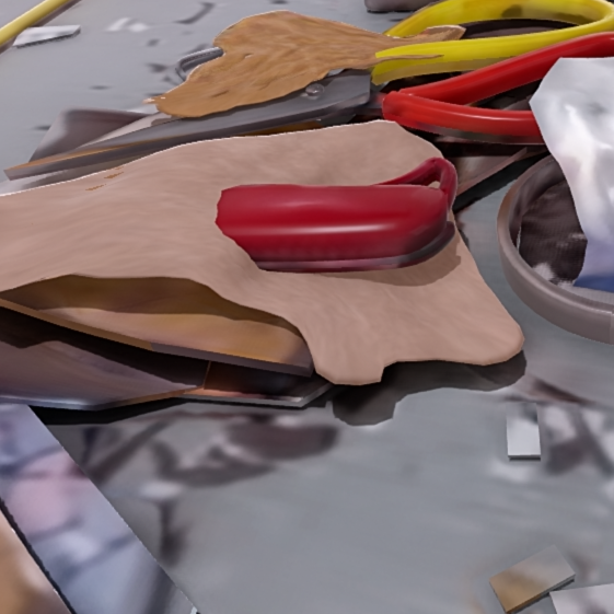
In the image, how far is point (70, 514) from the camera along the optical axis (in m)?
0.165

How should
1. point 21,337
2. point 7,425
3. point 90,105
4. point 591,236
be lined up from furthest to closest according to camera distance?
point 90,105
point 21,337
point 7,425
point 591,236

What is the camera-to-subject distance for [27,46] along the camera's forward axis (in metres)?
0.425

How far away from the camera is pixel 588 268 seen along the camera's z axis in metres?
0.164

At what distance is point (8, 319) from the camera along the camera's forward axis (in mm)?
216

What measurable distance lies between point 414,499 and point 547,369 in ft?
0.168

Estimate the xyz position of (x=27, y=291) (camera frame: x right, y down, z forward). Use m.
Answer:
(-0.085, -0.005, 0.206)

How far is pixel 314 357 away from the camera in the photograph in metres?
0.169

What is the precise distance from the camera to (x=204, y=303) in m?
0.192

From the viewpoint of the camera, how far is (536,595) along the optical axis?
0.134m

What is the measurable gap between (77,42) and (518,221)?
1.062 feet

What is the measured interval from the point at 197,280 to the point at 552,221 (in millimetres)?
111

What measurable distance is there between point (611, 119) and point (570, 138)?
0.040ft

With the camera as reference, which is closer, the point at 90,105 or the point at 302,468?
the point at 302,468

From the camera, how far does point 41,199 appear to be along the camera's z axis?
0.219 meters

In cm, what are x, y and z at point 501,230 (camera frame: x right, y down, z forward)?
(5.9, -2.3, 19.5)

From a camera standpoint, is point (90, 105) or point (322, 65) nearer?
point (322, 65)
